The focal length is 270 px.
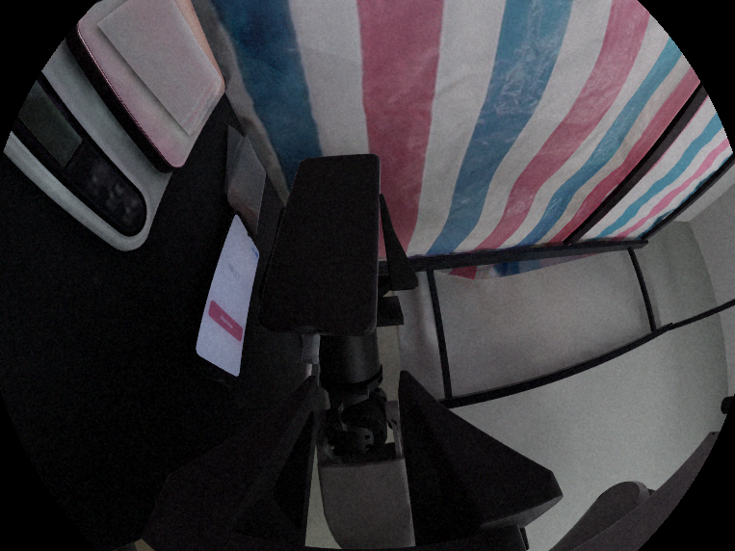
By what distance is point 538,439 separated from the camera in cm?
53.0

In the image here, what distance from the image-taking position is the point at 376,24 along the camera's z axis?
6.22 inches

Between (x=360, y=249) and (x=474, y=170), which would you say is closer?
(x=360, y=249)

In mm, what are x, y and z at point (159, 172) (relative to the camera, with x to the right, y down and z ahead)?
(-135, -67, 126)

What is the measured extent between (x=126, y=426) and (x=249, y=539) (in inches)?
5.48

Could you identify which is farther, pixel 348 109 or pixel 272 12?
pixel 348 109

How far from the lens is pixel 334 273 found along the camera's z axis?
17.5 cm

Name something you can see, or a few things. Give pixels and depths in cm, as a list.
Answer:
- plug (312, 344): 15.6 cm
- black phone (320, 208): 20.4 cm

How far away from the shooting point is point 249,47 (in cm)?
17.2

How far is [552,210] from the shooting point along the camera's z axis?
50.3 cm

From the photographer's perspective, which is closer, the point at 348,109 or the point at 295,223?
the point at 295,223

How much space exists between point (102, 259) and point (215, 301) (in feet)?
0.365

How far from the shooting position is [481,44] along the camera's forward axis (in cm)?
16.2

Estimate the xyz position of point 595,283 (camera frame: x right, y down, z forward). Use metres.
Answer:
(0.786, 0.028, 0.677)

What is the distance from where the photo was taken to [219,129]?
222 millimetres

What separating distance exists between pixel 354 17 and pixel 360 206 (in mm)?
176

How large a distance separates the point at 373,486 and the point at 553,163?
1.690ft

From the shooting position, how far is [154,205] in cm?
12.4
